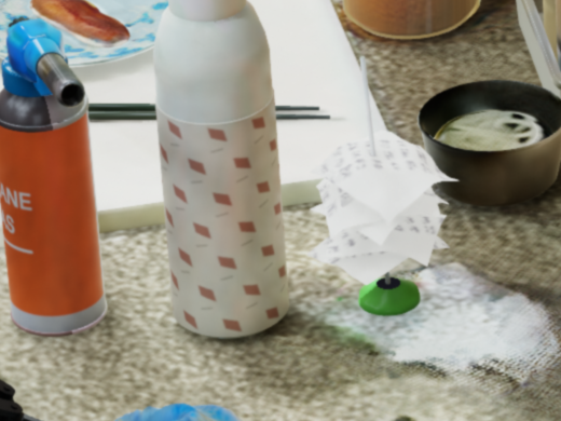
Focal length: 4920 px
Estimate the distance between the camera and the white order slips seen at (392, 226). Round it.
Answer: ~3.2m
What's the camera's distance to the surface at (132, 138)? Round it.
Answer: ~3.5m
Estimate depth: the surface at (424, 204). Round it.
Answer: ~3.2m
Is the white patterned bottle seen at (213, 116) more than 4m from where the picture was taken?
Answer: no
Depth to the orange butane torch seen at (43, 288), please. Round it.
Answer: ~3.3m
Estimate depth: the surface at (528, 175). Round it.
Answer: ~3.4m
